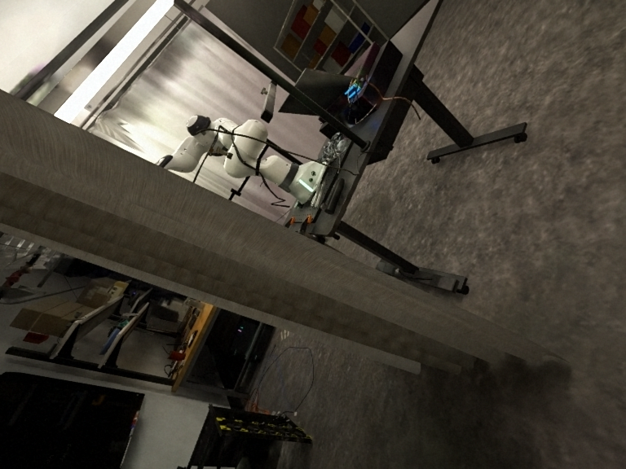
Which lies at a shorter distance from the camera: the spot at pixel (536, 138) or the black cylinder at (330, 205)?
1: the spot at pixel (536, 138)
2: the black cylinder at (330, 205)
-> 2
Can you tell how far the spot at pixel (318, 344) is from the camera?
1: 1.2 m
2: 3.3 m
3: 2.0 m
-> 3
quick q: the spot at pixel (410, 402) farther from cam than the spot at pixel (555, 273)?
1: No
2: Yes
-> 2
